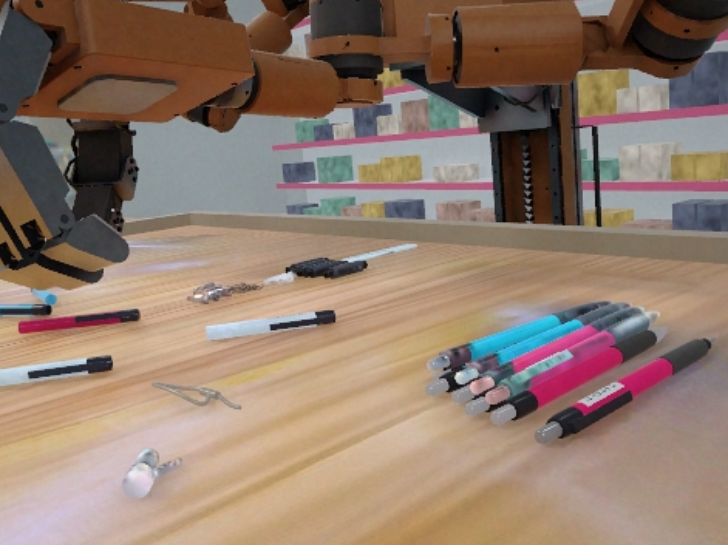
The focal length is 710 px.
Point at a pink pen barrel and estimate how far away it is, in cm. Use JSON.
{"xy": [129, 317], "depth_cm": 51.9}
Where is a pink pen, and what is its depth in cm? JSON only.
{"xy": [506, 408], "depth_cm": 28.3}
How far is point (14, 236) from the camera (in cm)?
38.8
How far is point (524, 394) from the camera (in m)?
0.291
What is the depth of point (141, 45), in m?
0.422
